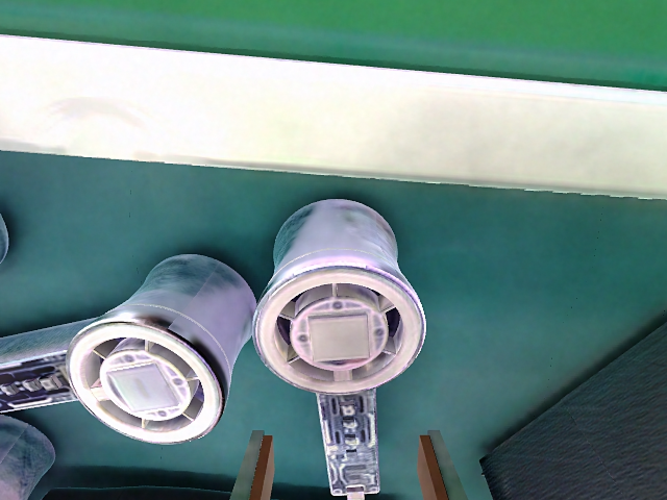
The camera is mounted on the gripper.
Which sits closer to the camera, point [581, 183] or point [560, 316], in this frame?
Point [581, 183] sits closer.
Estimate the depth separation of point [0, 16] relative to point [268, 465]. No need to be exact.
Point [0, 16] sits 3 cm further back.
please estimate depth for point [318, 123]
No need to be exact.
Close to 17 cm.
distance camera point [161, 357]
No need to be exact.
The depth is 15 cm.
